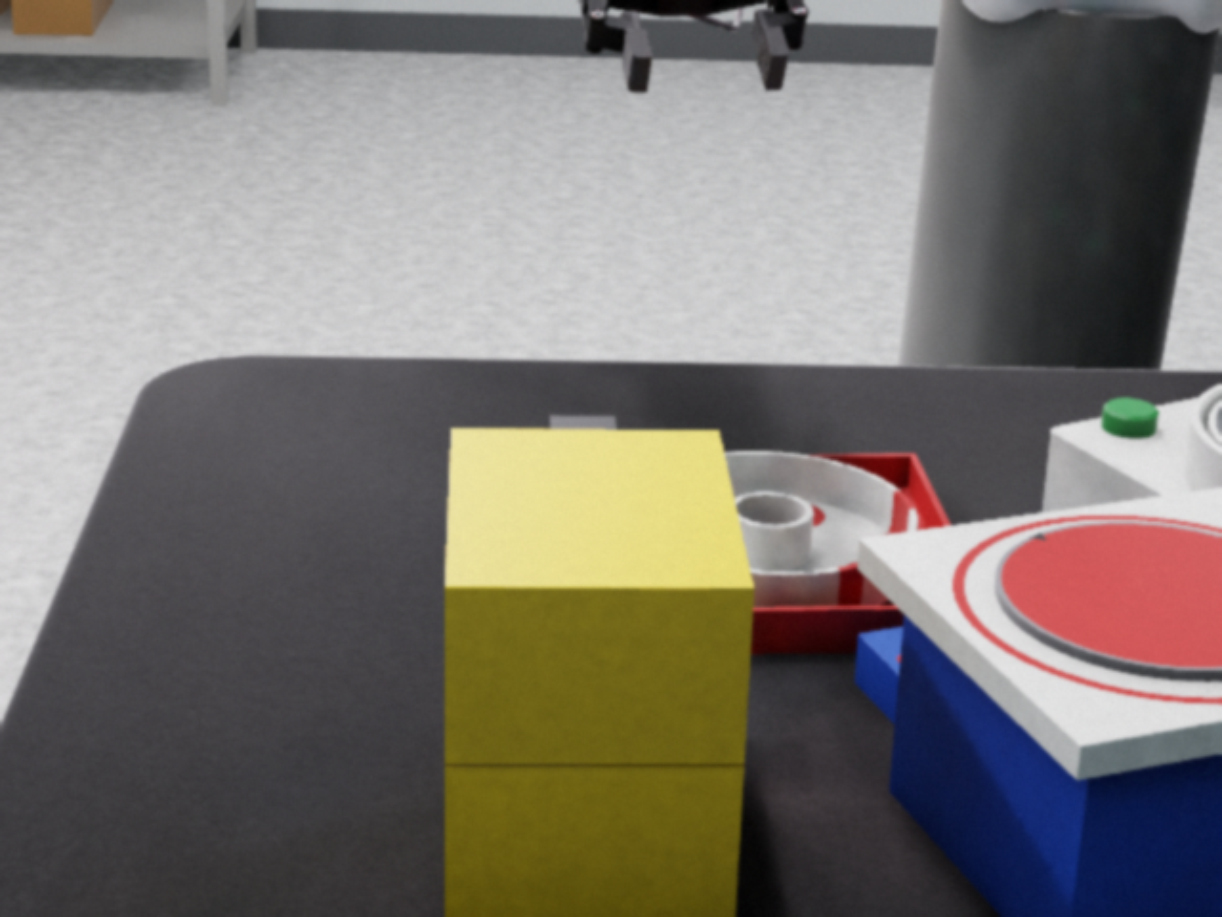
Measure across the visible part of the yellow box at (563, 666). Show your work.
Physical size ≈ 9.6 cm
Edges: (445, 666), (750, 666)
Size in pixels = 750 - 445 = 305 px
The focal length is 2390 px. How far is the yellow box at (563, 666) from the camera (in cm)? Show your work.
Distance = focal length · physical size / size in pixels = 2390 · 9.6 / 305 = 75.2 cm
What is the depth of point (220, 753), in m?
0.885
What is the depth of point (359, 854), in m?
0.825
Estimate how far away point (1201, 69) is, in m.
1.431
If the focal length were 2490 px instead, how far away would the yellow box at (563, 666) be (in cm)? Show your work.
Distance = focal length · physical size / size in pixels = 2490 · 9.6 / 305 = 78.4 cm
